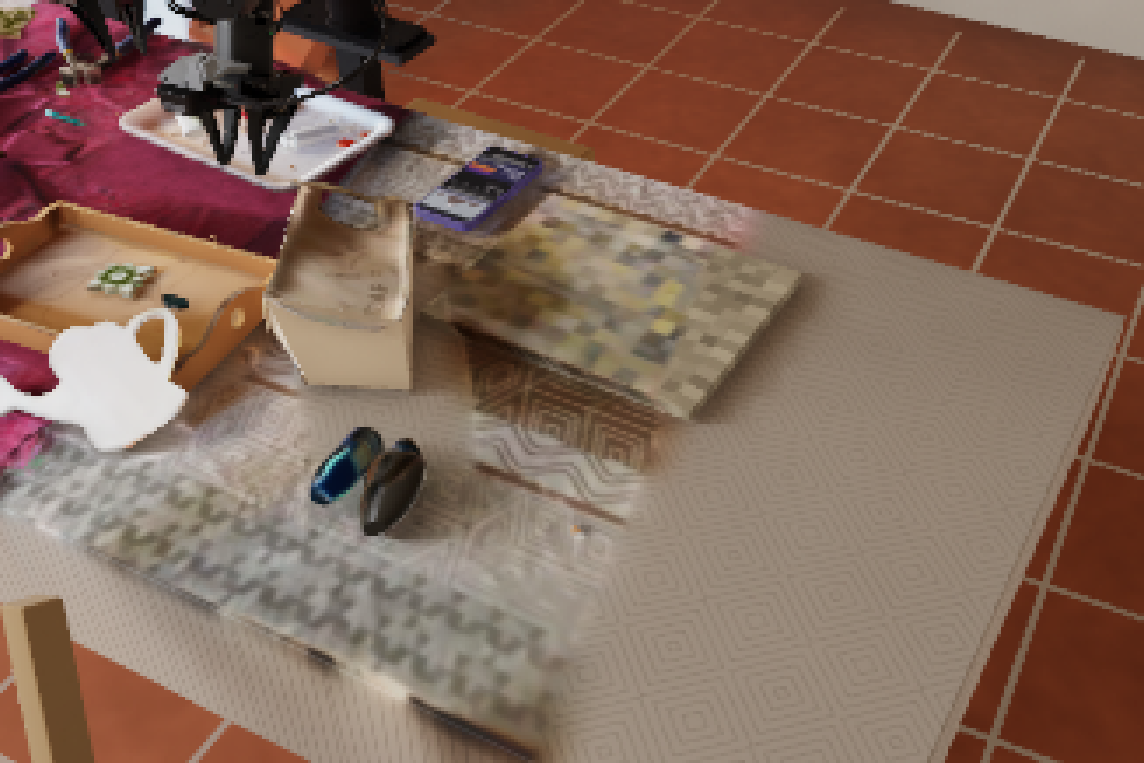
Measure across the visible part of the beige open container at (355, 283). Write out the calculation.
True span ≈ 13.0 cm
Edges: (269, 281), (412, 285)
Apparent span = √((412 − 269)² + (285 − 281)²) = 143 px
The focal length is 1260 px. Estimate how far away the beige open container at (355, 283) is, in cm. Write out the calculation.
Depth = focal length × true span / apparent span = 1260 × 13.0 / 143 = 114.5 cm
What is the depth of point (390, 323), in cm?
112.6
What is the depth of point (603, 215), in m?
1.374
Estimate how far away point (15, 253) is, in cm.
131.0
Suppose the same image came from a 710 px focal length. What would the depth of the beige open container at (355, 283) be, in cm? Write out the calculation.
Depth = focal length × true span / apparent span = 710 × 13.0 / 143 = 64.5 cm
